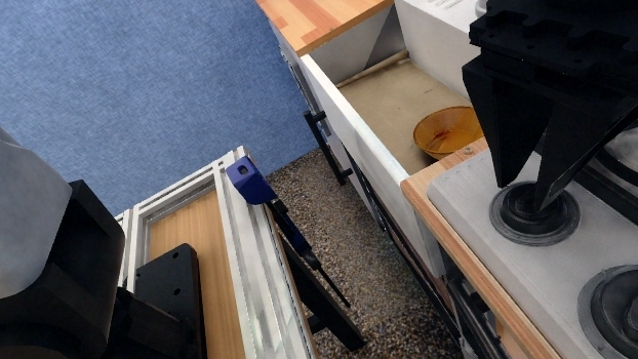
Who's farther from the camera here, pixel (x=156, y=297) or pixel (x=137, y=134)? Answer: Pixel (x=137, y=134).
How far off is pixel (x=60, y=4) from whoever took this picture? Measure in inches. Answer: Approximately 30.3 in.
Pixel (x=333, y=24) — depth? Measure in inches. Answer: Approximately 21.8 in.
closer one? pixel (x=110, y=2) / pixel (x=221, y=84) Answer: Pixel (x=110, y=2).
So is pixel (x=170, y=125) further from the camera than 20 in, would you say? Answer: Yep.
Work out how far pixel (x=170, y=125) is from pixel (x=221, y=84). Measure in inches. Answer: Approximately 7.0 in.
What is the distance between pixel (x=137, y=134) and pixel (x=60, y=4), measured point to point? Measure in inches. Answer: Approximately 12.8 in.
